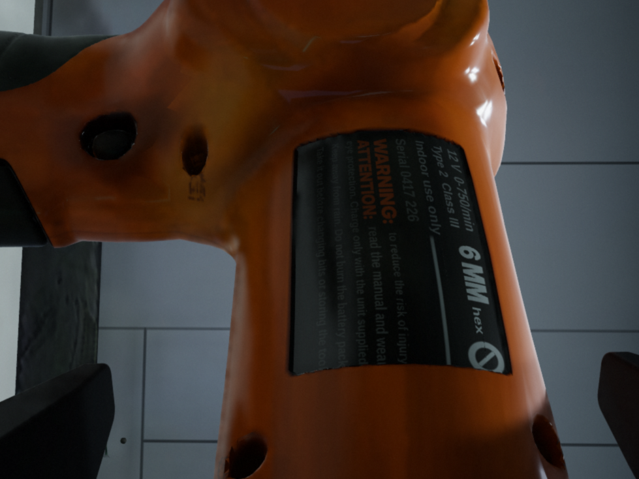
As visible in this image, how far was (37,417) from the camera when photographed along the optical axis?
81mm

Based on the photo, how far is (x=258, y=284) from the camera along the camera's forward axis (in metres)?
0.095

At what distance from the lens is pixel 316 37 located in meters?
0.104

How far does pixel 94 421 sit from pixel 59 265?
1.384 meters

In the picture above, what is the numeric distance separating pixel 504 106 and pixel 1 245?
105 mm

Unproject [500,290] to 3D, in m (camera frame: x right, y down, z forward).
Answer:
(0.026, 0.007, 0.090)

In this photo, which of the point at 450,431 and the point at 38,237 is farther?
the point at 38,237

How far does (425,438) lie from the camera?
0.071 meters

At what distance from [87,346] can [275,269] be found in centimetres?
157.4

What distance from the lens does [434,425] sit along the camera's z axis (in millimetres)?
72

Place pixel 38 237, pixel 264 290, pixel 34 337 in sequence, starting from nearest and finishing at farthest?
pixel 264 290 → pixel 38 237 → pixel 34 337

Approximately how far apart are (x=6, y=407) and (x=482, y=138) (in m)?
0.091

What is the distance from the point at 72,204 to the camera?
0.118m

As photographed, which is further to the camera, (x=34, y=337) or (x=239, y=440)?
(x=34, y=337)

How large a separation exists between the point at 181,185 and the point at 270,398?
0.052 m

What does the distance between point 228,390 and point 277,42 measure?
58mm

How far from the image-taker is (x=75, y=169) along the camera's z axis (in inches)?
4.63

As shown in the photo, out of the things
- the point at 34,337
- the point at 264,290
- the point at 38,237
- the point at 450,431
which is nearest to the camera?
the point at 450,431

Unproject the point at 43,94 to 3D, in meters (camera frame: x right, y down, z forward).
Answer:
(-0.055, -0.029, 0.124)

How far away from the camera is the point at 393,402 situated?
74 millimetres

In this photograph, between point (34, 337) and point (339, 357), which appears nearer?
point (339, 357)

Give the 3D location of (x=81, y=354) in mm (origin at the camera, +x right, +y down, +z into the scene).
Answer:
(-576, 279, 1499)

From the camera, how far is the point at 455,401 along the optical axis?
0.244 feet
